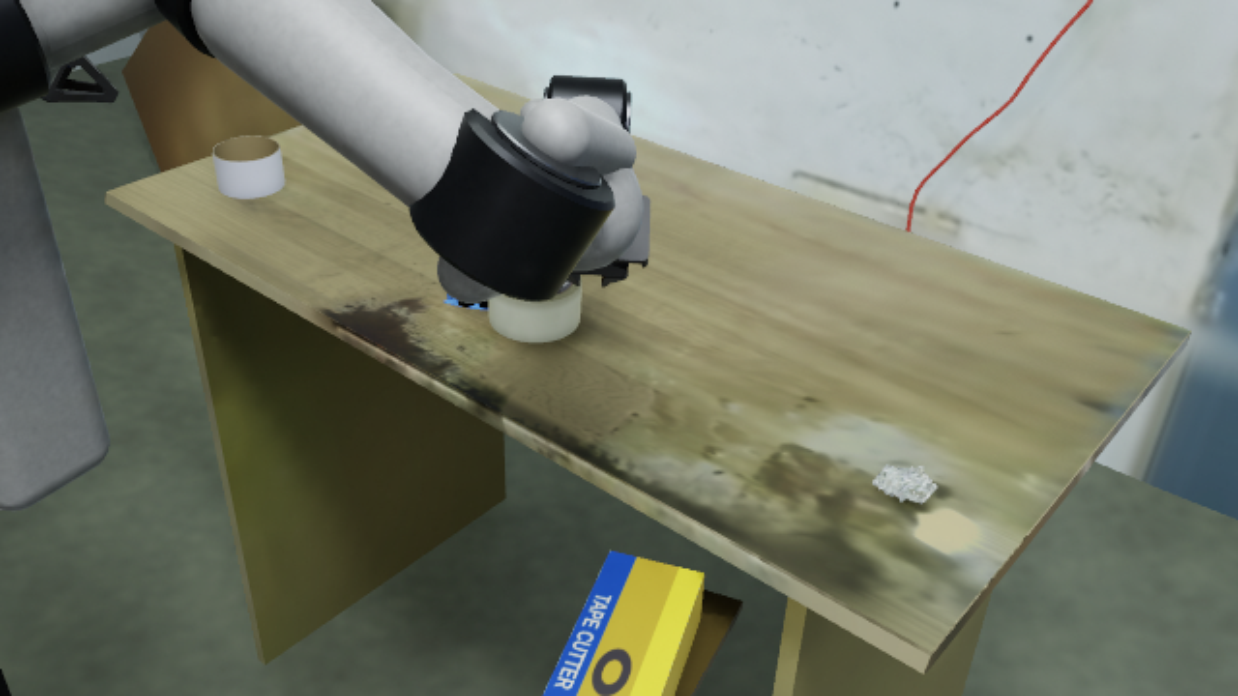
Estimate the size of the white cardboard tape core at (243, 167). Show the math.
Actual size ≈ 7.7 cm
Edge pixels: (217, 172), (282, 161)
Size in the image = √((282 − 217)² + (172 − 161)²) = 66 px
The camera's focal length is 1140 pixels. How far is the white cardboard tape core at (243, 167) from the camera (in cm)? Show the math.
Distance from the camera = focal length × actual size ÷ size in the image = 1140 × 7.7 ÷ 66 = 133.0 cm
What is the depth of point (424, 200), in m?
0.559
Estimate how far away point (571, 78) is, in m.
0.829
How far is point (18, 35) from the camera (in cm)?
56.0
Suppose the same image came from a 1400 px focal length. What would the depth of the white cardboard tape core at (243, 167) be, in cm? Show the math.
Distance from the camera = focal length × actual size ÷ size in the image = 1400 × 7.7 ÷ 66 = 163.3 cm
